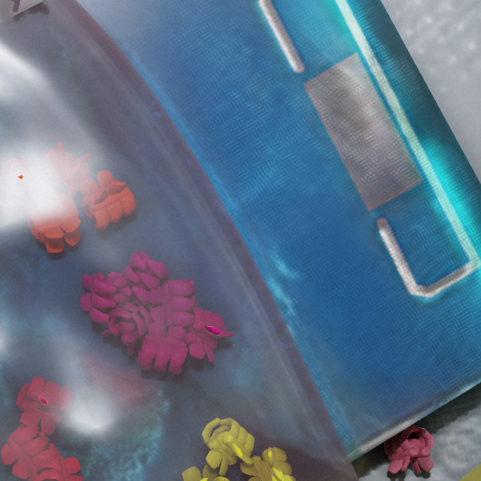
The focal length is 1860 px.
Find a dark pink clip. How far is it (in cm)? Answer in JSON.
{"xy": [403, 443], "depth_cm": 48.7}
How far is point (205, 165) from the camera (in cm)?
47.4
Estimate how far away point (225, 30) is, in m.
0.477
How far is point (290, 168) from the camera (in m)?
0.476
